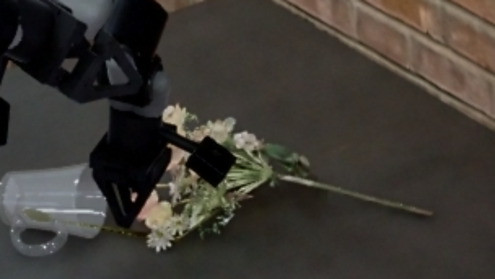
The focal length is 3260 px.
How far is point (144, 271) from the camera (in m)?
3.437
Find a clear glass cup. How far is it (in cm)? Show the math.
Location: (35, 203)
Edge pixels: (48, 169), (57, 249)
Size in pixels = √((57 − 48)² + (249 − 169)²) = 81 px
Real size ≈ 8.9 cm
Distance from the camera = focal length × real size ÷ size in pixels = 3260 × 8.9 ÷ 81 = 358.2 cm
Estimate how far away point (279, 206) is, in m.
3.539
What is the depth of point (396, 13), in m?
3.764
